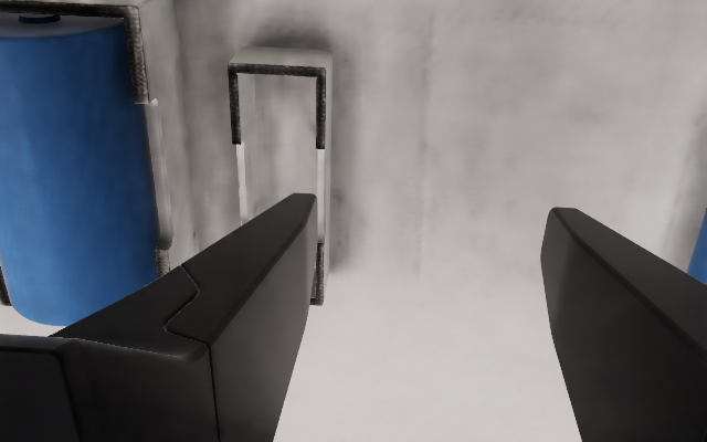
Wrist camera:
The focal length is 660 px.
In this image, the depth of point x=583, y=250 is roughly 0.091 m.
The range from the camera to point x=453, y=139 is 0.142 m.
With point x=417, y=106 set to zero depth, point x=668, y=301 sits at -0.065 m.
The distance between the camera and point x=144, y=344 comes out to 0.061 m.
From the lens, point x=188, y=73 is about 0.139 m away.
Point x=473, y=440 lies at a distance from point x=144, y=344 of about 0.143 m.
